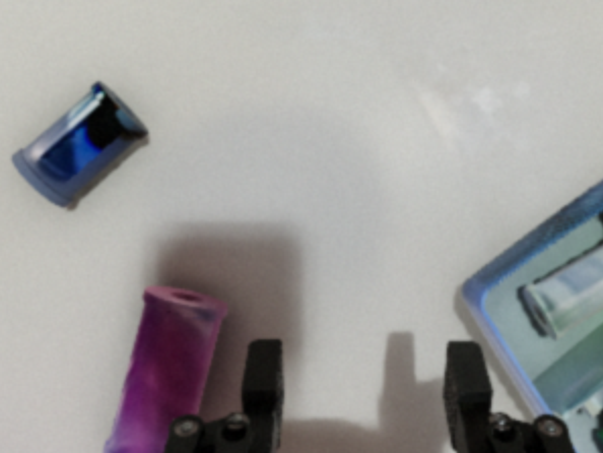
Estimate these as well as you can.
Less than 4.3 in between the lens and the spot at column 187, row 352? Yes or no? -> no
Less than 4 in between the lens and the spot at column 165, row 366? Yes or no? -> no
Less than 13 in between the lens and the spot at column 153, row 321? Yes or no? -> yes
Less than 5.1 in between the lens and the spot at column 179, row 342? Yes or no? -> no
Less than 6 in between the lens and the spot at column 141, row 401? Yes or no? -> no
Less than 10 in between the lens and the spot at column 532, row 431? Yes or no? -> yes
